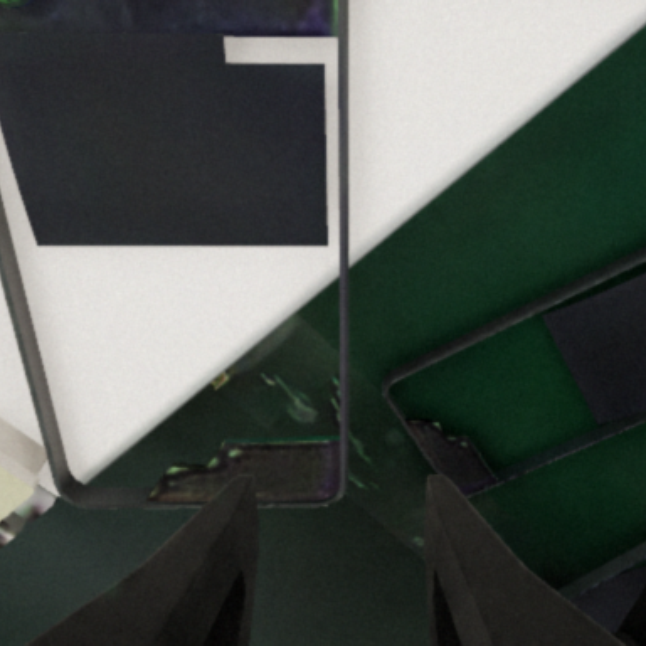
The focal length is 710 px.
<question>Side offset from my fingertips to the point at (226, 116)?</question>
<answer>2.4 cm to the left</answer>
<question>Is the point at (206, 194) right of the gripper or left of it?</question>
<answer>Left</answer>
<question>how far forward along the gripper's pointing direction is the point at (226, 116) relative to the finger tips</question>
<answer>5.4 cm</answer>
